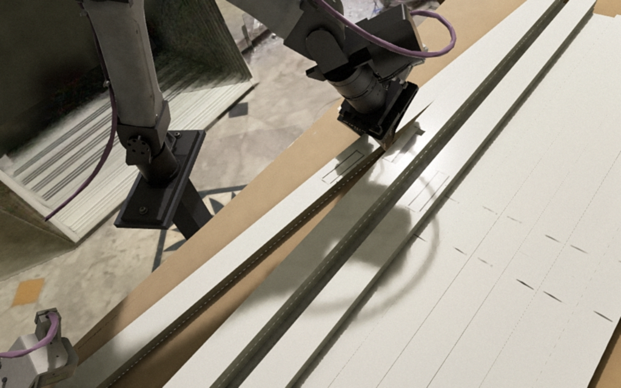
Which has the larger depth value, the spot at pixel (481,179) or the white slat at (288,283)?
Answer:
The spot at pixel (481,179).
How far away from the viewer does the spot at pixel (530,33) sit? Roughly is fine.
Answer:
0.77 metres.
How far does the camera sit from the spot at pixel (604,182)? Roughly is fine.
Answer:
0.57 metres.
Which object, the spot at pixel (523,383) or the spot at pixel (123,344), has more distance to the camera?
Answer:
The spot at pixel (123,344).
what is distance of the spot at pixel (615,285) to the camera
Roughly is fine.
Answer:
0.49 metres.
For this image, determine the depth of the spot at pixel (219,337). Roughly is fine.
Answer:
0.48 metres.
